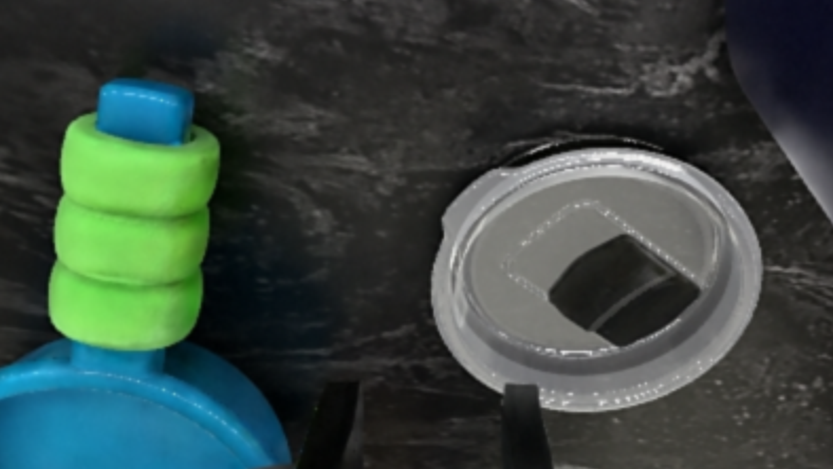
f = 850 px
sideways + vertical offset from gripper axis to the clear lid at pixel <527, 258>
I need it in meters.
Right by 0.025 meters, up by 0.011 meters
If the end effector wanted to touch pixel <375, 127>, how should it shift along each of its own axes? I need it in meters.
Left by 0.017 meters, up by 0.049 meters, forward by 0.068 meters
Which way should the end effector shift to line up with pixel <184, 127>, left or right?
Left
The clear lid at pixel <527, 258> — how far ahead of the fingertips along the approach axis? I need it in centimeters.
Approximately 7.2 centimeters
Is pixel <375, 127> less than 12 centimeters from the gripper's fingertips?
Yes
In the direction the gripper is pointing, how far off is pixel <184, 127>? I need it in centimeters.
Approximately 4.5 centimeters
